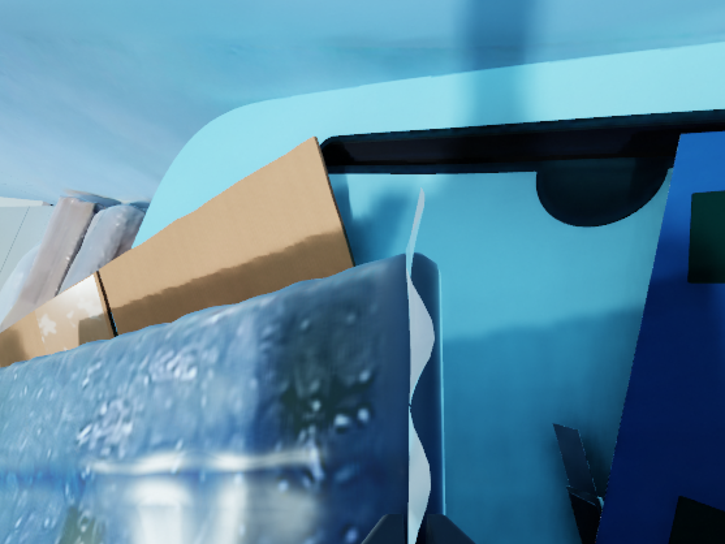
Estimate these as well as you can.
Compared with pixel 228,178, is pixel 221,238 closer to the camera? (yes/no)
Yes.

How far apart are pixel 339,39 and pixel 182,12 in real space, point to point (mm)?
Looks like 86mm.

Pixel 182,12 is how far from the camera (mm)?
I'd estimate 286mm.

How far does pixel 339,39 lie from the point of view of this shot (mm)?
Close to 263mm.

